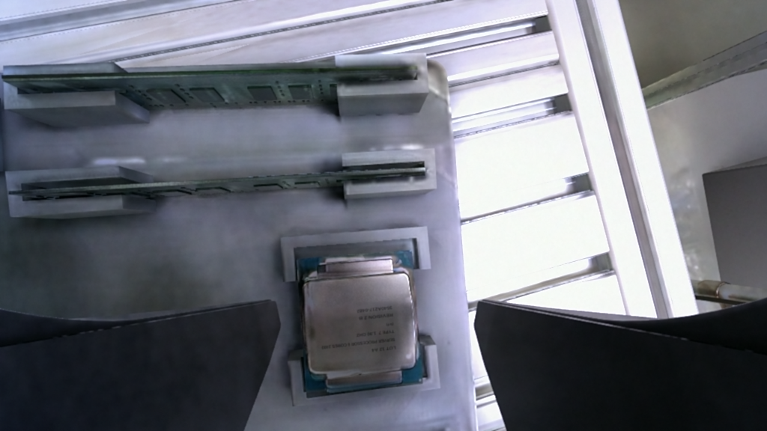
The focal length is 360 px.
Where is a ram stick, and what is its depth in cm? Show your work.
Position in the image: (212, 187)
Opposite edges: (31, 197), (421, 174)
Span in pixels = √((421 - 31)² + (197 - 174)²) = 391 px
Physical span ≈ 13.2 cm
Distance = focal length × physical span / span in pixels = 360 × 13.2 / 391 = 12.2 cm
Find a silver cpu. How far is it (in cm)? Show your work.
Position in the image: (337, 319)
Opposite edges: (354, 254), (364, 390)
Span in pixels = √((364 - 354)² + (390 - 254)²) = 136 px
Physical span ≈ 5.2 cm
Distance = focal length × physical span / span in pixels = 360 × 5.2 / 136 = 13.8 cm
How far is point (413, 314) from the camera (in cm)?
13.7
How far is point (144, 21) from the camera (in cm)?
15.2
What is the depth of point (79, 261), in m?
0.141
